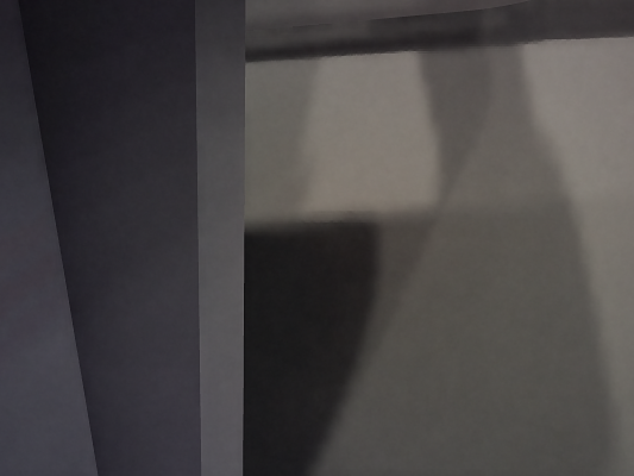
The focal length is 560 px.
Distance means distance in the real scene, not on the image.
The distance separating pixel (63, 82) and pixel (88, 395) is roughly 0.123 m.
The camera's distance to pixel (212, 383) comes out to 0.235 m.
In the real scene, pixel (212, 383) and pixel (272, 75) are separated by 0.281 m, point to point.
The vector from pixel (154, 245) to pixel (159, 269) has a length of 0.009 m.
